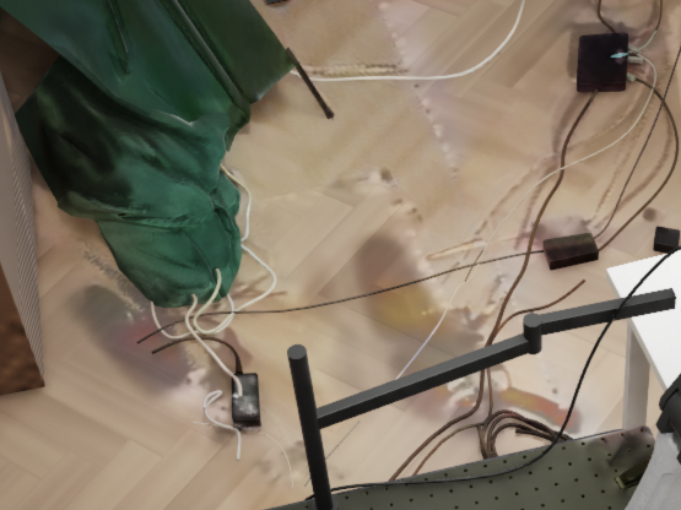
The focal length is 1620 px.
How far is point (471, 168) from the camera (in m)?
3.898
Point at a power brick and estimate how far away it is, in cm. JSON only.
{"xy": [574, 255], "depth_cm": 363.4}
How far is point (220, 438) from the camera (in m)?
3.435
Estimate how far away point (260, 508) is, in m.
3.305
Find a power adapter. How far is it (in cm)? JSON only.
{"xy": [246, 411], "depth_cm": 342.6}
